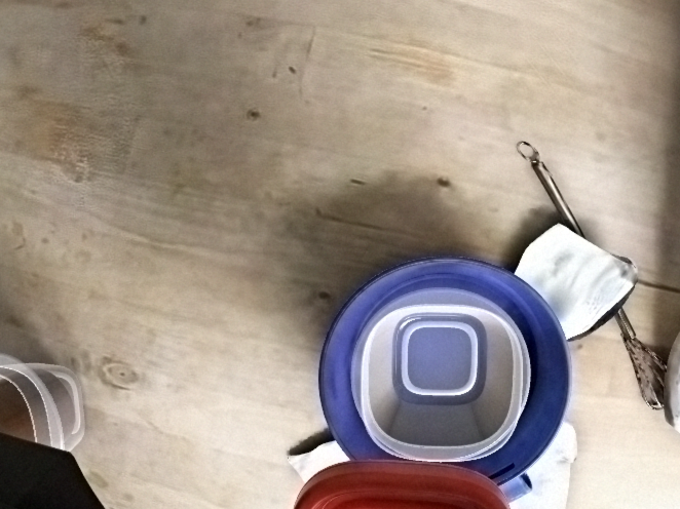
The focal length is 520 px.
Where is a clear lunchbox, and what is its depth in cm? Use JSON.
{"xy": [407, 366], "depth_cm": 25.6}
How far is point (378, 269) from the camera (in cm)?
26.4
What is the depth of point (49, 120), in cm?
25.2
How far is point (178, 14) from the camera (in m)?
0.26
